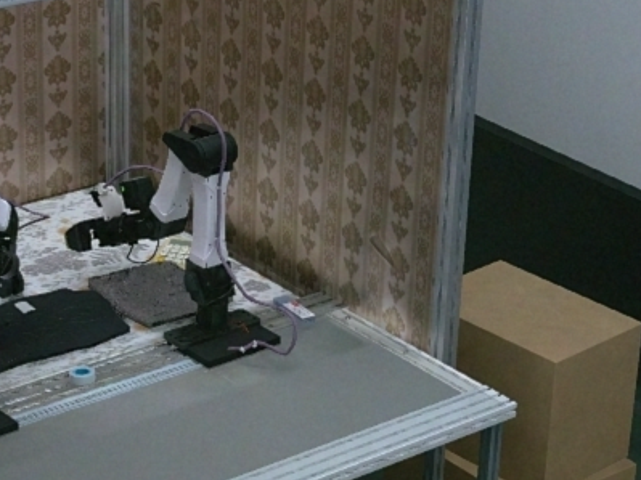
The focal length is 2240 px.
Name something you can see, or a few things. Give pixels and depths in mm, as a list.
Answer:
- grey folded cloth (153, 283): 4623 mm

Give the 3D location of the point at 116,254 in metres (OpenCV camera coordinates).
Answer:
(-0.436, 0.031, 4.807)

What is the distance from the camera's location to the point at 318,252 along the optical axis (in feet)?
15.283

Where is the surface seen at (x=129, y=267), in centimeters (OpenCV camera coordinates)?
(-40.0, 5.7, 469.8)

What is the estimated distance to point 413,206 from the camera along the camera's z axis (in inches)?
172.27

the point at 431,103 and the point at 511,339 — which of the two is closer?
the point at 431,103

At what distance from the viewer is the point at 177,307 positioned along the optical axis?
4.527 meters

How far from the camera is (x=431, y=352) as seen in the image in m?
4.441

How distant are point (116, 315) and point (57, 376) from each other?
9.91 inches

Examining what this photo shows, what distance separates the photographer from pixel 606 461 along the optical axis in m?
4.706

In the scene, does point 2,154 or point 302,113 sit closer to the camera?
point 302,113

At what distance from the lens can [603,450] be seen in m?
4.683

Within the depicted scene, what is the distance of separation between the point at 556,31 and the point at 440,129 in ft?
4.239

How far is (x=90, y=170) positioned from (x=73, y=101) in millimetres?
182

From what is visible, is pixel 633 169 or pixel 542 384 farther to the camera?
pixel 633 169

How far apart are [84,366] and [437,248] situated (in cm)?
71.9

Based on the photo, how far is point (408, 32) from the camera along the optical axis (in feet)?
13.993

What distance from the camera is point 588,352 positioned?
14.832 ft
